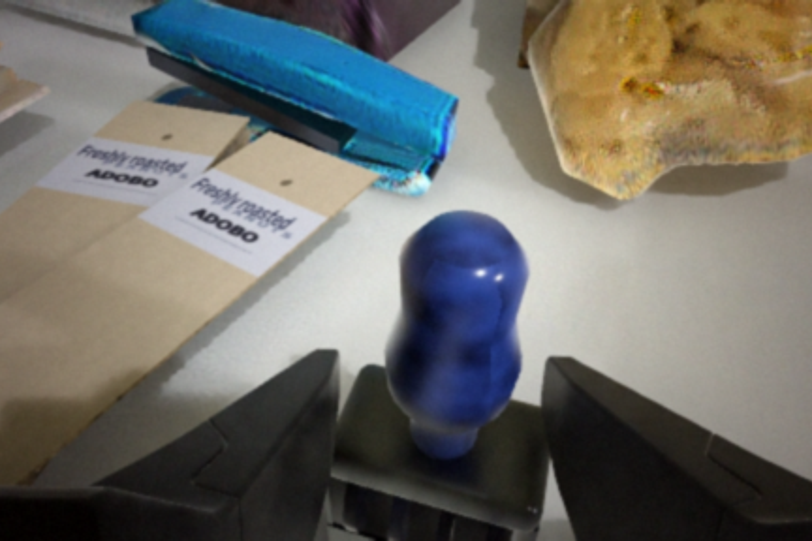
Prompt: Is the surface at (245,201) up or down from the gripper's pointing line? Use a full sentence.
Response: In gripper coordinates, pointing straight at the surface at (245,201) requires the gripper to move up.

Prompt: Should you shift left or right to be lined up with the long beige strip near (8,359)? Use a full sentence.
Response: Aligning the TCP with the long beige strip near (8,359) requires a shift to the left.

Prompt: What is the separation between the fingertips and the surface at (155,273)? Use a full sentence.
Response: The straight-line distance between the gripper tips and the surface at (155,273) is 8.9 cm.

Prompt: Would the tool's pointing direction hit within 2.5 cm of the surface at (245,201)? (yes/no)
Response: no

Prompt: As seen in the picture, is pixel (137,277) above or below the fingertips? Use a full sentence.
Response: In the picture, pixel (137,277) is above the fingertips.

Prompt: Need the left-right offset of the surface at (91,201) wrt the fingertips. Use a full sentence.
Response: Lining my fingers up with the surface at (91,201) takes a sideways move of 9.9 cm left.

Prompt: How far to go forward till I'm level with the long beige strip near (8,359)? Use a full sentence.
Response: Only counting the approach direction, the long beige strip near (8,359) is forward of the fingertip plane by 2.8 cm.

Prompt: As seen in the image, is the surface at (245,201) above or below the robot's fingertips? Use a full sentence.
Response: In the image, the surface at (245,201) is above the robot's fingertips.

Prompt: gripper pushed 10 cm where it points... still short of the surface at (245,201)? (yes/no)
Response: no

